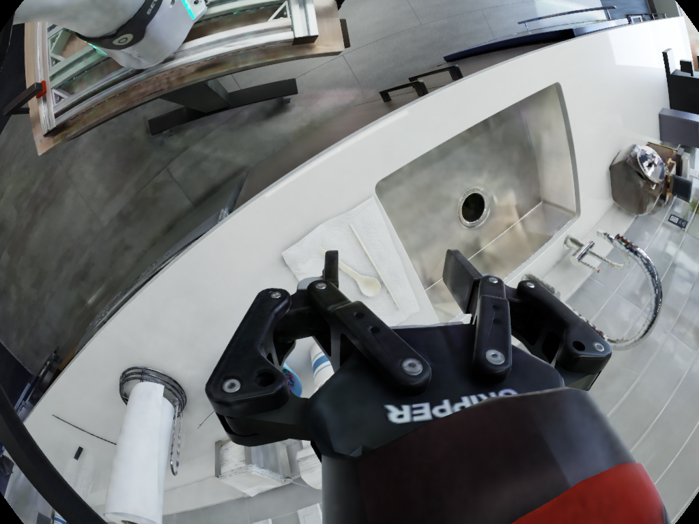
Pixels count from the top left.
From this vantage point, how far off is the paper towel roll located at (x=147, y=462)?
313 mm
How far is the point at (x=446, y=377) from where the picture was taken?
76 mm
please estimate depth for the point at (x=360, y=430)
61 mm
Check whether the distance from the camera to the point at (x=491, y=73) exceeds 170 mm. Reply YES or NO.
YES
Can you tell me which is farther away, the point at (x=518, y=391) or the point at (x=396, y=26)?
The point at (x=396, y=26)
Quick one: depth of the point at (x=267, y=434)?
73 mm
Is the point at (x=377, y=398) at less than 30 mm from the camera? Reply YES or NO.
NO
